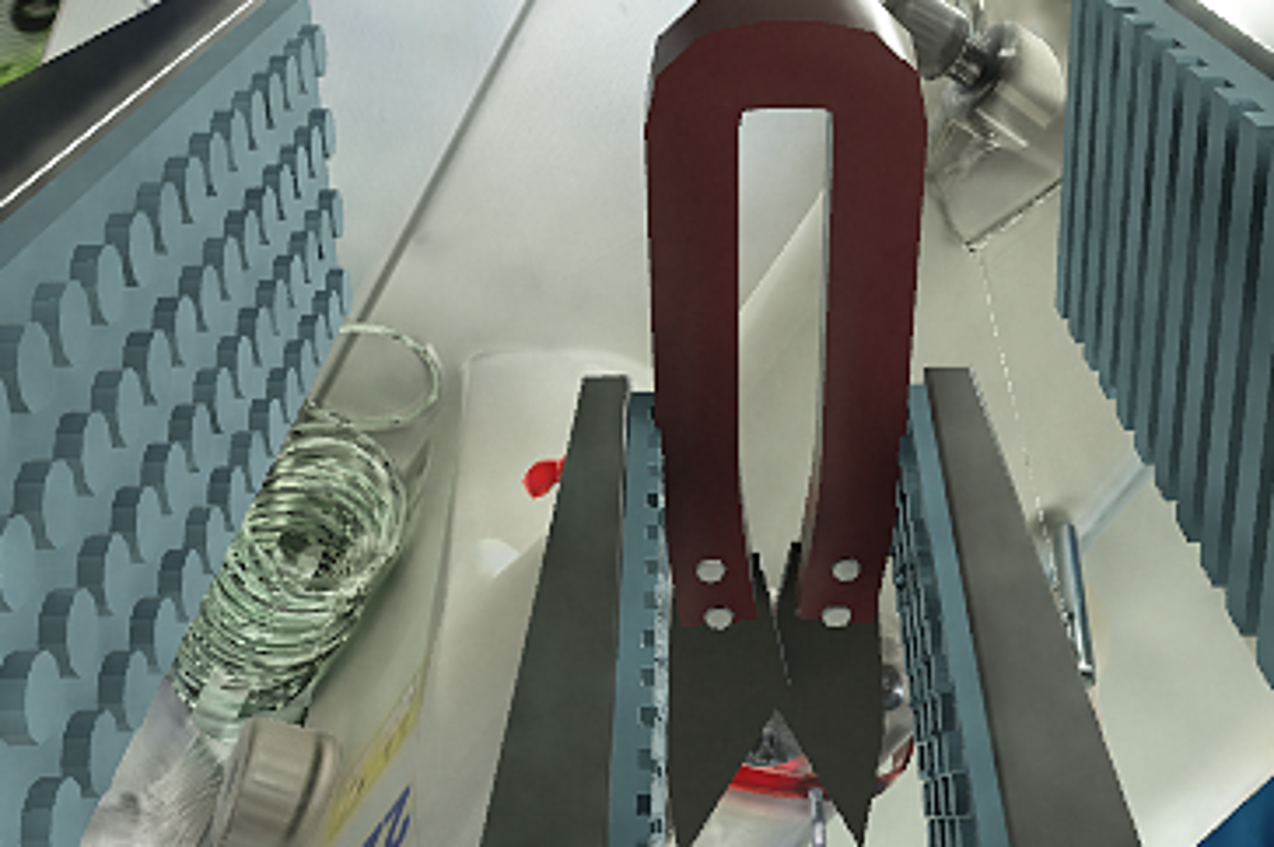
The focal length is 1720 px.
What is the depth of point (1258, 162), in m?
0.07
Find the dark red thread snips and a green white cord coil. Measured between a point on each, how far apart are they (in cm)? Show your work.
Dark red thread snips: pixel (792, 656), depth ≈ 18.8 cm
Green white cord coil: pixel (341, 610), depth ≈ 55.5 cm
Gap across the image ≈ 13.6 cm
Depth gap = 55.5 - 18.8 = 36.7 cm
Distance = sqrt(gap across the image^2 + depth gap^2) = sqrt(13.6^2 + 36.7^2) = 39.1 cm
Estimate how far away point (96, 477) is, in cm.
6.4
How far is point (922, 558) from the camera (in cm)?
15.0
